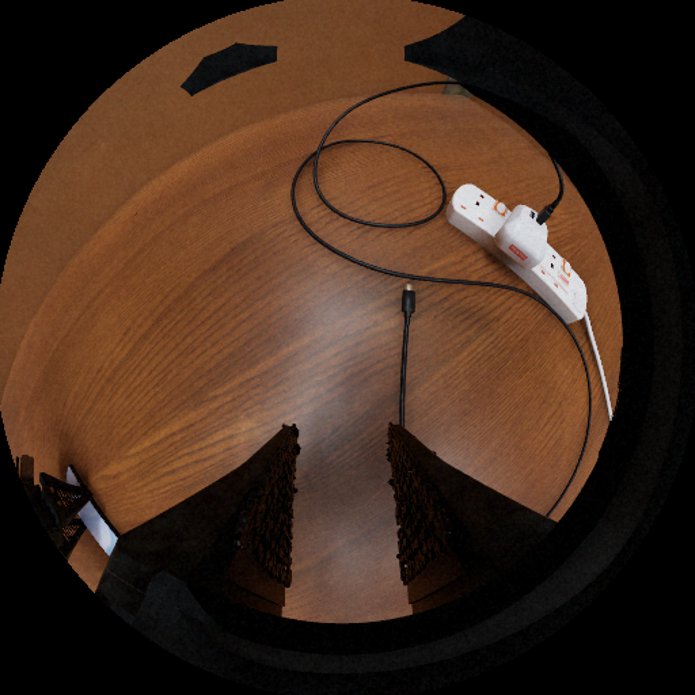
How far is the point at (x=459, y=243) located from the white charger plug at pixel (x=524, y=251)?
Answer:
Somewhere around 7.0 cm.
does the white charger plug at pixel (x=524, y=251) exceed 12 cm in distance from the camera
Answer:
Yes
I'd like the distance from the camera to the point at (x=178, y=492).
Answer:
Somewhere near 16.3 cm.
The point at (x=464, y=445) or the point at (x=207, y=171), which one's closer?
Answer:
The point at (x=464, y=445) is closest.
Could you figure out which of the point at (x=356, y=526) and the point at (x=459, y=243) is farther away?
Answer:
The more distant is the point at (x=459, y=243).
